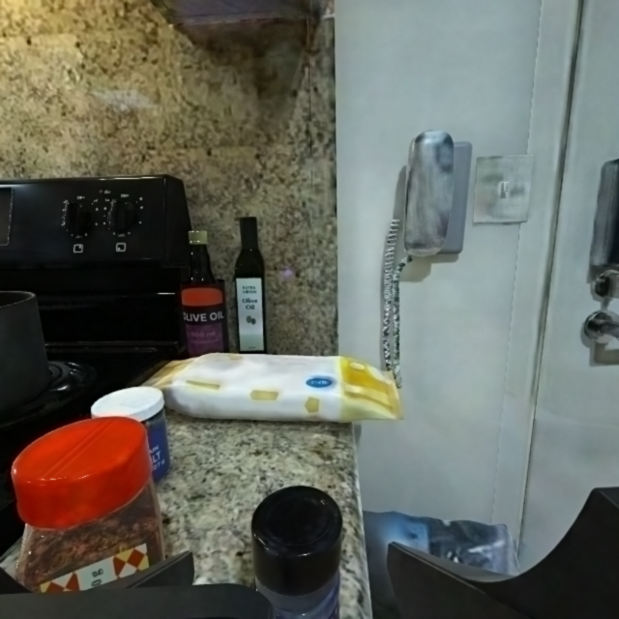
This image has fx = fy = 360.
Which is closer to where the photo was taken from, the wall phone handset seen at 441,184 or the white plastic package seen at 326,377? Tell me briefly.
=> Closer: the white plastic package
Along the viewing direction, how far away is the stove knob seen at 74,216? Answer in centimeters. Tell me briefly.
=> Approximately 56.8 cm.
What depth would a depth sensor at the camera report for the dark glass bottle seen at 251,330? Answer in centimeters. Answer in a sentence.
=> Its depth is about 62.6 cm.
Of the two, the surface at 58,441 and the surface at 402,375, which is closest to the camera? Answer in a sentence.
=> The surface at 58,441 is closest.
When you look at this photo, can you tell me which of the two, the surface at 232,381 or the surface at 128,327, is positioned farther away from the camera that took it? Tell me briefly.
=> Farther: the surface at 128,327
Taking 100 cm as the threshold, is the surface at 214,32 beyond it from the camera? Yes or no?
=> No
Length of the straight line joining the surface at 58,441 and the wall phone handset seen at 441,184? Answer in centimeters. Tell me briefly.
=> Estimated: 58.0 cm.
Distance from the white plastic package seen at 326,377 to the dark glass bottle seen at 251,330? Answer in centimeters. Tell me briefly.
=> 20.0 cm or so.
